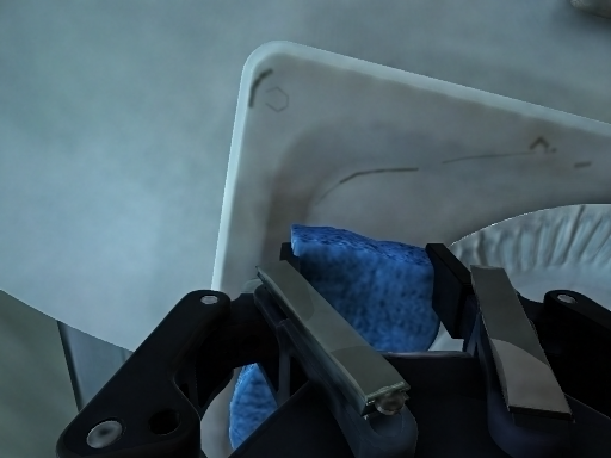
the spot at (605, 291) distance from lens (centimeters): 21.1
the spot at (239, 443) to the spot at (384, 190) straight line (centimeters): 13.2
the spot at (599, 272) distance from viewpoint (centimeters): 20.6
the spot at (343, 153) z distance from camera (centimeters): 18.4
